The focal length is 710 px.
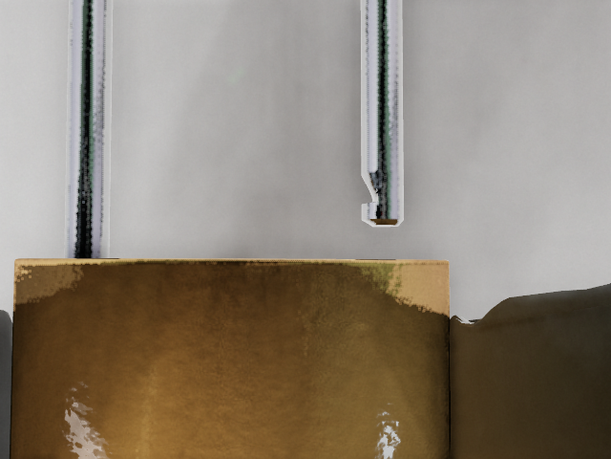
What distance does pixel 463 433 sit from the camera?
0.276ft

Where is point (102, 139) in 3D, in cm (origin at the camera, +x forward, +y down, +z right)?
(9.3, -1.2, -2.6)

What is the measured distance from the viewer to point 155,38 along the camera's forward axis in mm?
138

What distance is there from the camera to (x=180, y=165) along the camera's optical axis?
13.7cm

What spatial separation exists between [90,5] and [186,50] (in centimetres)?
4.6

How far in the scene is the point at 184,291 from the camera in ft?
0.281

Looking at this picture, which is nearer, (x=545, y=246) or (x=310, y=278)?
(x=310, y=278)

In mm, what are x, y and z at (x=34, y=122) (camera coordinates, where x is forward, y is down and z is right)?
(138, -21, -52)

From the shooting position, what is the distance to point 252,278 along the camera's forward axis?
0.086 m

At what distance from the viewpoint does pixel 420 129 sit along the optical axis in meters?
0.137

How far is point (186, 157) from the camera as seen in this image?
13.7 cm

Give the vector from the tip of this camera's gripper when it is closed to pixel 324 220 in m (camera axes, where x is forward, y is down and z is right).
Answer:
(0.042, -0.014, 0.013)

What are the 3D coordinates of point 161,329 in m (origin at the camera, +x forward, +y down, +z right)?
(0.086, 0.012, -0.017)

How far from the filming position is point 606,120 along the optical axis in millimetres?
136

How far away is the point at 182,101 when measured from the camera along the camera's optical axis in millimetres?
138

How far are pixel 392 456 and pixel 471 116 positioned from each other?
73mm

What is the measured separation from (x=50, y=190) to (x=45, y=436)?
6.2cm

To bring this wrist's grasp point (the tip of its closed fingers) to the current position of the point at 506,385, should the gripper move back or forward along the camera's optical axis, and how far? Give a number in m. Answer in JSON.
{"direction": "back", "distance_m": 0.025}

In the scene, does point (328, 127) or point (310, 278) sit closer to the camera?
point (310, 278)

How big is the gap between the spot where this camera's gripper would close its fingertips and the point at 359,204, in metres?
0.050

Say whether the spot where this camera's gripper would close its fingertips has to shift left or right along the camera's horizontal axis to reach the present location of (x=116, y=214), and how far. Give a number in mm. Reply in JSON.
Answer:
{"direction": "left", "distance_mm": 27}

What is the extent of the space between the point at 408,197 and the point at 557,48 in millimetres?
41

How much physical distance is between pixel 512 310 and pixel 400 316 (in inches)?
1.02

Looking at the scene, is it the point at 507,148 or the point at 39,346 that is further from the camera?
the point at 507,148

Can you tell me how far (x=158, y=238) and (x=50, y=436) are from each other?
5.5 cm
